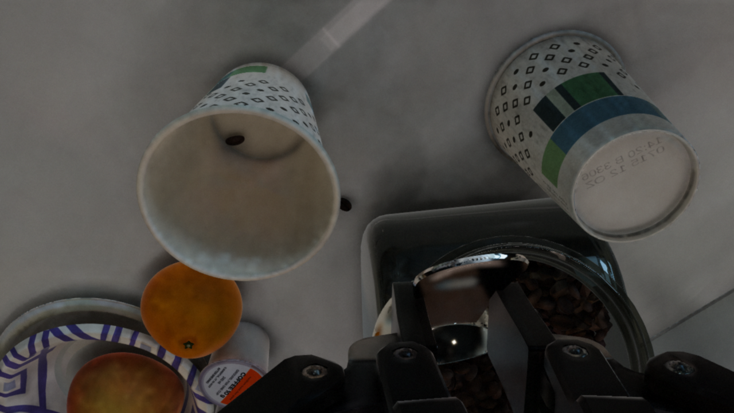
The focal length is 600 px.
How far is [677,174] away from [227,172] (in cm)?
23.7

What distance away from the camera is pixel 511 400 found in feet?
0.476

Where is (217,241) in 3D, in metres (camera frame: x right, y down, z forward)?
(-0.075, 0.018, 0.304)

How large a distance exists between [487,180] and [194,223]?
0.196 m

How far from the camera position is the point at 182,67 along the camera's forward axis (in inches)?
13.89

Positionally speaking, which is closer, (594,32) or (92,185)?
(594,32)

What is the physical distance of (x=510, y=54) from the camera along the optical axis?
0.360 meters

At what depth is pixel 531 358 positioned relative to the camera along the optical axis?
13.0 cm

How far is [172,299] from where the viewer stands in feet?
1.234

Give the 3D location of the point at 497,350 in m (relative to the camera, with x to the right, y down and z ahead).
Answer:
(0.034, 0.038, 0.159)

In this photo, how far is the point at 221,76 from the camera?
35.7 cm

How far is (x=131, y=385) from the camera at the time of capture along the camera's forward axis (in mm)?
412

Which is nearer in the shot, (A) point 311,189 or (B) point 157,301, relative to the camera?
(A) point 311,189

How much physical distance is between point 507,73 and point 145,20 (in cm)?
21.0

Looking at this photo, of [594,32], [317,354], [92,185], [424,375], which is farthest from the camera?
[317,354]

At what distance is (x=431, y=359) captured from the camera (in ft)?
0.392

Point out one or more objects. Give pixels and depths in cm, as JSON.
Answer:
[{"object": "orange fruit", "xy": [198, 300], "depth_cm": 37.7}]

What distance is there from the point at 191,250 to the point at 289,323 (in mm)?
178
